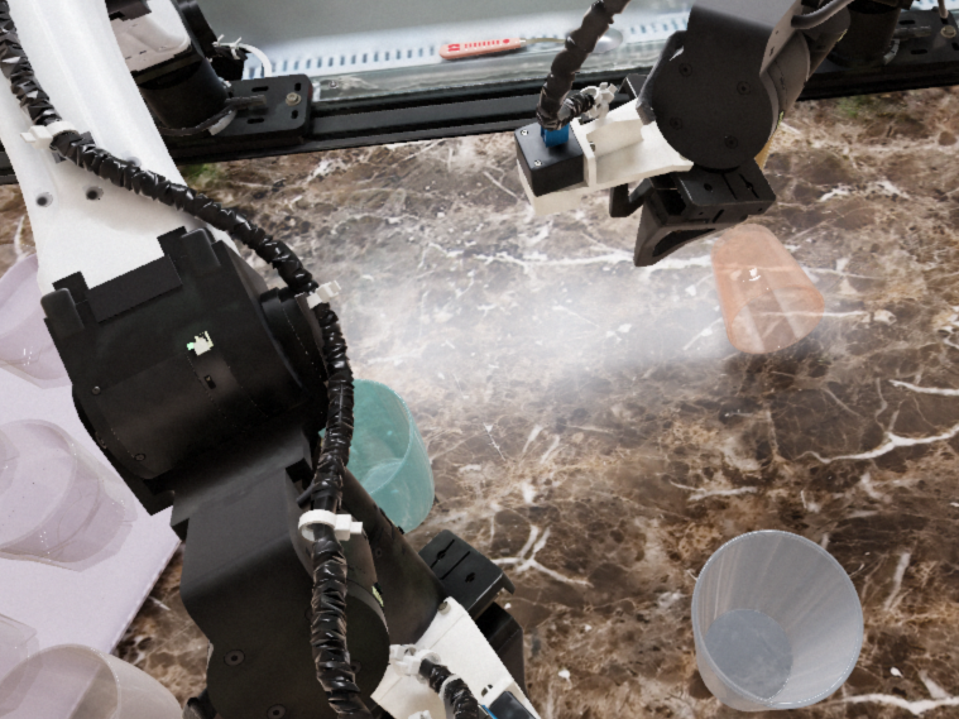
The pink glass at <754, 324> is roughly 7 cm across.
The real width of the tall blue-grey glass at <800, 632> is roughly 8 cm.
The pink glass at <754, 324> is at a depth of 64 cm.
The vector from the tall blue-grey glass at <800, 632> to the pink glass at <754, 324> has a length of 23 cm.
